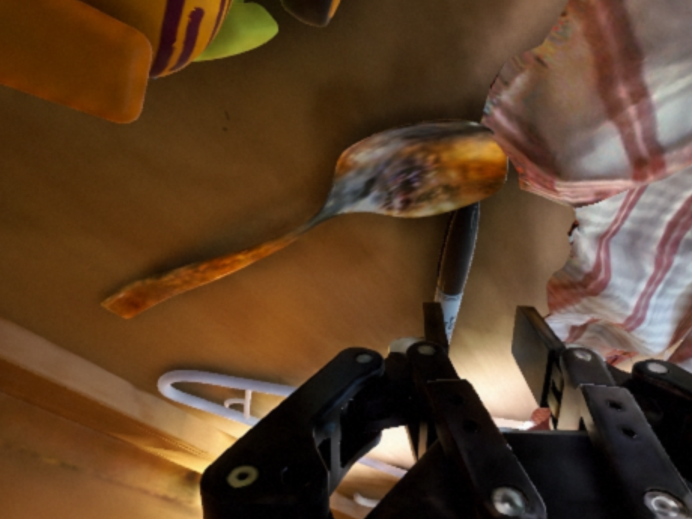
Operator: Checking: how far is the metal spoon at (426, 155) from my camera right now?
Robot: 145 mm
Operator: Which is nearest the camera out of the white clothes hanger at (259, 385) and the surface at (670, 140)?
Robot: The surface at (670, 140)
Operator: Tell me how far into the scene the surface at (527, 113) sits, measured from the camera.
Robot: 115 mm
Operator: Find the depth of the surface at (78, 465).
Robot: 289 mm
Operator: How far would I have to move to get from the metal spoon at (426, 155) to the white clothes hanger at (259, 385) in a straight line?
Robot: 192 mm
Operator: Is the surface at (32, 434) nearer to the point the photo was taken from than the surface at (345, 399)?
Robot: No
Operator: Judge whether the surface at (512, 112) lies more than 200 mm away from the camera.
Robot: No
